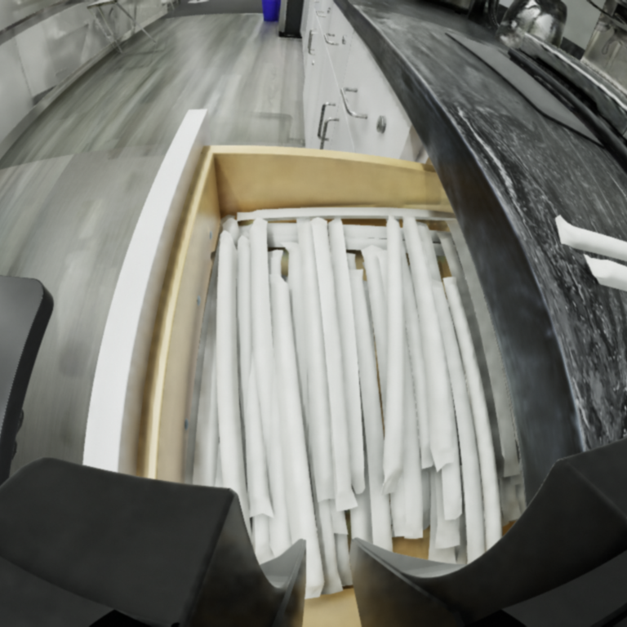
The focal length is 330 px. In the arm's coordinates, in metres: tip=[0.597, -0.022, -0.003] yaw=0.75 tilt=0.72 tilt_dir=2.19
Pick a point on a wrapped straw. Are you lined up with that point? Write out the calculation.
Wrapped straw: at (395, 368)
Where the gripper would land if lowered straight down: (307, 524)
Gap right in the picture ≈ 0.060 m
Gap up in the picture ≈ 0.100 m
Picture right, in the arm's axes = (cos(yaw), sin(yaw)) = (cos(0.75), sin(0.75)) = (0.732, 0.682)
Picture up, in the arm's axes = (-sin(yaw), cos(yaw)) = (-0.682, 0.732)
Move = gap right × picture right + gap up × picture up = 0.060 × (0.732, 0.682) + 0.100 × (-0.682, 0.732) = (-0.024, 0.114) m
Goal = tip + move = (0.597, -0.022) + (-0.024, 0.114) = (0.573, 0.092) m
Distance to move = √((-0.024)² + 0.114²) = 0.116 m
Lined up (within 0.02 m)? 0.116 ≥ 0.02, so no
